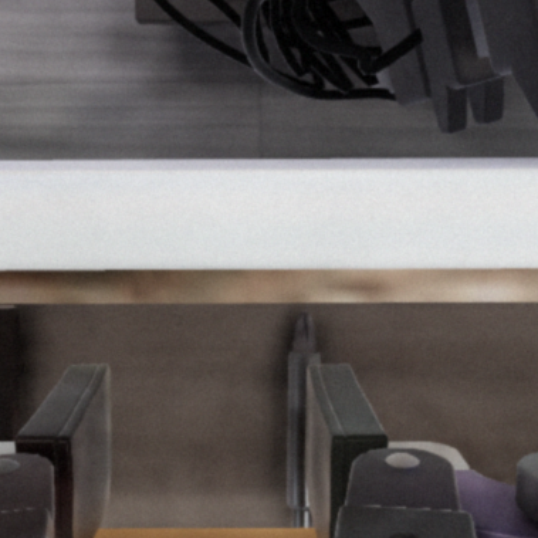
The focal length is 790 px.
> fingers to the surface at 513,30 how far
[mm] Don't use digits.
One hundred nineteen millimetres
